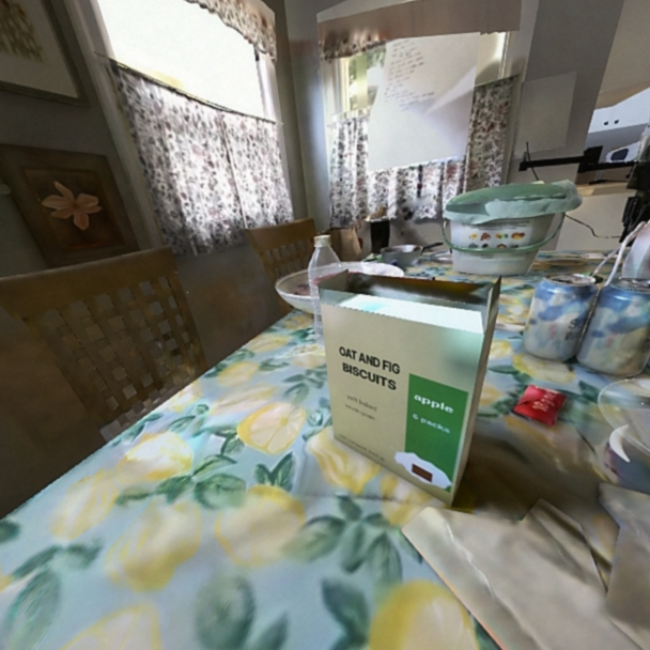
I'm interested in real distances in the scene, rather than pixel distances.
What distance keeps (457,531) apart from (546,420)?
18.0 cm

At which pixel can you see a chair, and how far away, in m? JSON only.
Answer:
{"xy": [16, 302], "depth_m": 0.521}

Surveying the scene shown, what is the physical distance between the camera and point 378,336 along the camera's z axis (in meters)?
0.212

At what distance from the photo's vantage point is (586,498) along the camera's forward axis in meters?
0.235

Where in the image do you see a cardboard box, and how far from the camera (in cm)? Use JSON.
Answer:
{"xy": [429, 354], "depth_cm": 19.0}

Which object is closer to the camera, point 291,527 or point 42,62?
point 291,527

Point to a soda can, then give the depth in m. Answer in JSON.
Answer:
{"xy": [647, 308], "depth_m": 0.324}

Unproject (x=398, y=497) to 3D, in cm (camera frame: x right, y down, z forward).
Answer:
(6.7, 16.1, 24.5)

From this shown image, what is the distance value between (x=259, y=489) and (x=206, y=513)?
0.051m

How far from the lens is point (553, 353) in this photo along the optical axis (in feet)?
1.318

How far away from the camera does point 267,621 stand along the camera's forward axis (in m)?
0.176

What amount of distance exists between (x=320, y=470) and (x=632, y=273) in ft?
1.852

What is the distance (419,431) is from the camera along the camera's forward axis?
0.223 metres

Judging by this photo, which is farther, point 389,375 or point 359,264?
point 359,264

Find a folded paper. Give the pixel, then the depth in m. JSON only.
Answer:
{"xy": [514, 582], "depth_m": 0.186}

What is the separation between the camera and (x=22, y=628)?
0.178 meters

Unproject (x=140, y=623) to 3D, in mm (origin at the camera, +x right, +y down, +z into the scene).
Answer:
(-132, 212, 178)

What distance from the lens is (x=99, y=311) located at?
2.202ft

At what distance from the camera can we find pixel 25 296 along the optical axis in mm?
536

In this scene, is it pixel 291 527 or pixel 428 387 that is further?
pixel 291 527

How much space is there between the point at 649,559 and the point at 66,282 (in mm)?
993
